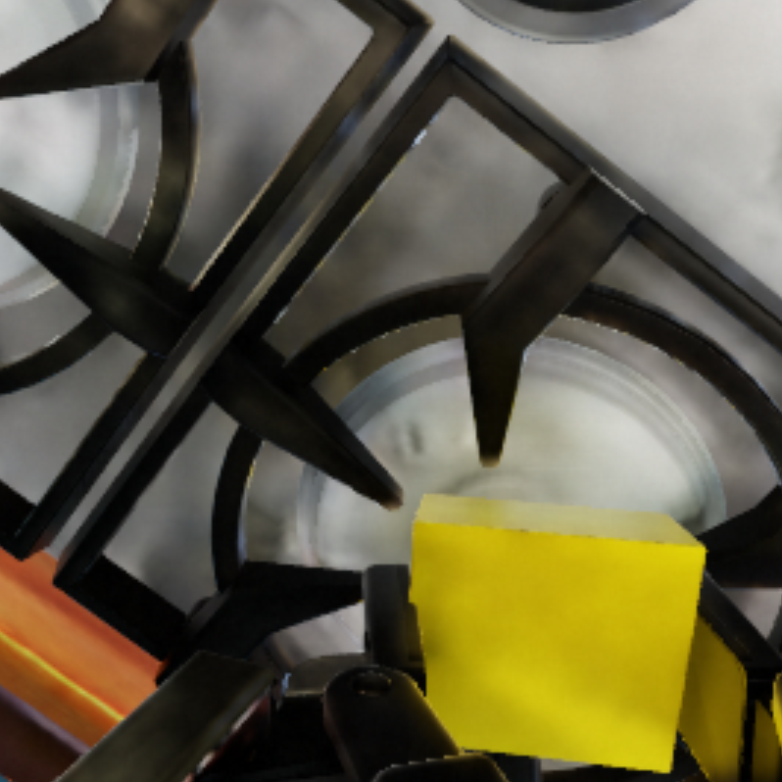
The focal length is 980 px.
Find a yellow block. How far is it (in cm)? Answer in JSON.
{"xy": [568, 621], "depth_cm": 14.1}
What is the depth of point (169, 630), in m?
0.213
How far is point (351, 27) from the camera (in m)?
0.172
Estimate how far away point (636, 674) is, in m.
0.142
